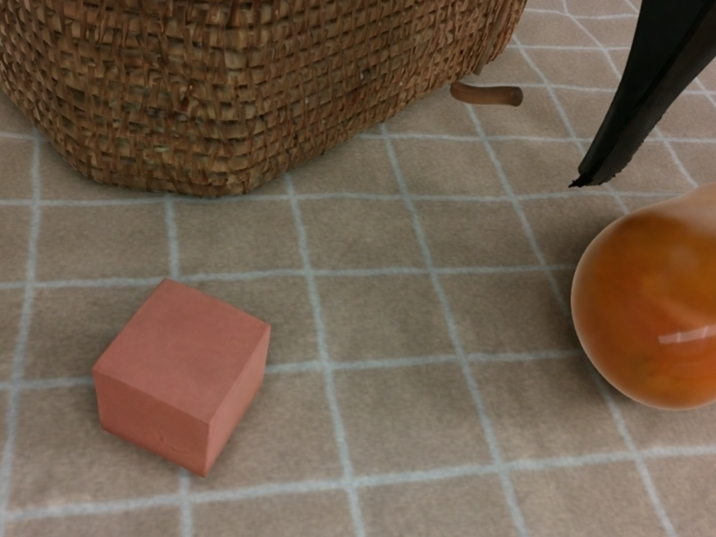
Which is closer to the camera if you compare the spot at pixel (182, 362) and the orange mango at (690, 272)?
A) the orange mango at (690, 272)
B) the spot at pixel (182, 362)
B) the spot at pixel (182, 362)

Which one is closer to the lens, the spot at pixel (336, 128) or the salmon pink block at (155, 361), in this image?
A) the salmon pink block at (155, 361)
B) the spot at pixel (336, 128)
A) the salmon pink block at (155, 361)

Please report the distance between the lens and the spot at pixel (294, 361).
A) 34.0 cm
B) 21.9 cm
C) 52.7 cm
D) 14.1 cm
B) 21.9 cm

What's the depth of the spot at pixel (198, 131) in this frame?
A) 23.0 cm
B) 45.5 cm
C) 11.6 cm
A) 23.0 cm

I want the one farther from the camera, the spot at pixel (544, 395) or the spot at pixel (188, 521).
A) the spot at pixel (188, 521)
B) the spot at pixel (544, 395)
B) the spot at pixel (544, 395)

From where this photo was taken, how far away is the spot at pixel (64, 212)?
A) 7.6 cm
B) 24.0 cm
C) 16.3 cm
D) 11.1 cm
B) 24.0 cm

